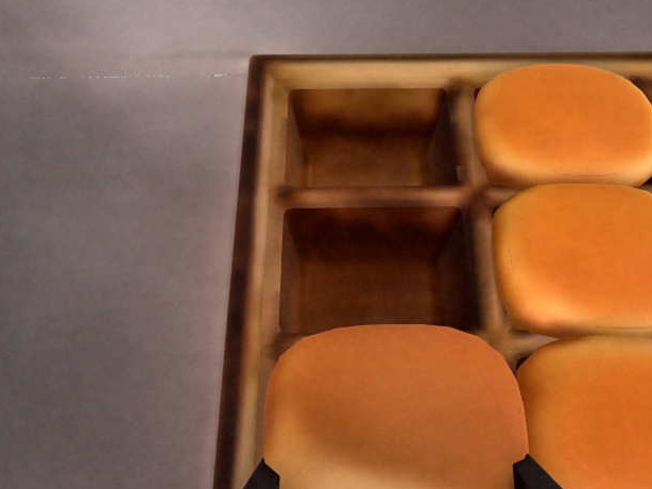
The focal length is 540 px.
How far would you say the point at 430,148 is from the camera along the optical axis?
21.4cm

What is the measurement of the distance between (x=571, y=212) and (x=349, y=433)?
0.094 meters

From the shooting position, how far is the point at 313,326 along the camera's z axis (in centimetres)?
19.2

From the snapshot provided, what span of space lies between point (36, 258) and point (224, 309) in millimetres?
61

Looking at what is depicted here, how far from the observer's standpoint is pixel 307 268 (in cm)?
20.1

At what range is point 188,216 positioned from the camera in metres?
0.174

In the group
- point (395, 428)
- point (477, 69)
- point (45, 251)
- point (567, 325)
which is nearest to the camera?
point (395, 428)

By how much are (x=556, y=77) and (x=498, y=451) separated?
0.413 ft

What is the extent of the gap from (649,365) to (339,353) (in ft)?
0.272

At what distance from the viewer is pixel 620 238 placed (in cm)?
14.9

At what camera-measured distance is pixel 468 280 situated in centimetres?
16.3

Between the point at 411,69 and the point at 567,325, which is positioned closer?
the point at 567,325

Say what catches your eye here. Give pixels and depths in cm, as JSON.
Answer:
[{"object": "golden loaf", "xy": [624, 268], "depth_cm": 14.6}]

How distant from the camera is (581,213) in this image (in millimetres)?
154

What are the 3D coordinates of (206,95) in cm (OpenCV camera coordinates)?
(-4.2, -5.3, 19.4)

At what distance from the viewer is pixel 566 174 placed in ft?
0.540

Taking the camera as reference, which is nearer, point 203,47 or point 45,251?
point 45,251

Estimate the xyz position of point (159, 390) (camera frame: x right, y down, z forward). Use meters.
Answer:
(-0.045, 0.039, 0.151)
